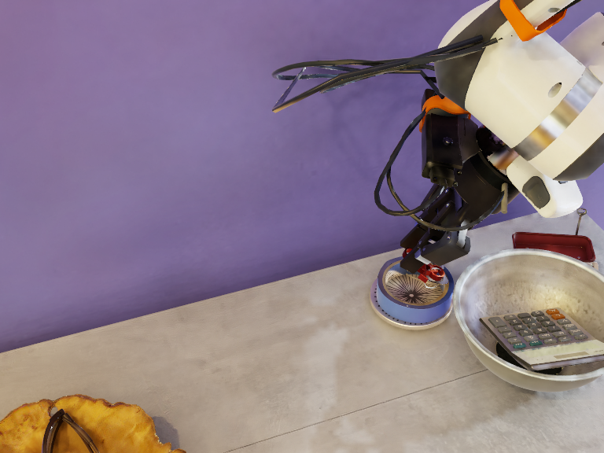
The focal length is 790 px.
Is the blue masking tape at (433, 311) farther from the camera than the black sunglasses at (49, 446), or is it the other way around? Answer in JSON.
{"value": "blue masking tape"}

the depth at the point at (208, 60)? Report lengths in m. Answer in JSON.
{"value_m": 0.814}

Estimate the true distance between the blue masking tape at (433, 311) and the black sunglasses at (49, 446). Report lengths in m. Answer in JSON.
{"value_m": 0.453}

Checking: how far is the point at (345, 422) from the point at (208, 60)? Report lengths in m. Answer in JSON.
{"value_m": 0.411}

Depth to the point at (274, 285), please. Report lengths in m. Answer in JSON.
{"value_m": 1.012}

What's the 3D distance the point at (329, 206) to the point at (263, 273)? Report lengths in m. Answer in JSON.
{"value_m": 0.126}

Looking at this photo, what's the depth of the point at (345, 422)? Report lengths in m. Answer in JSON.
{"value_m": 0.853}

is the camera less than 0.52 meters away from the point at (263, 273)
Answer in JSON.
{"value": false}

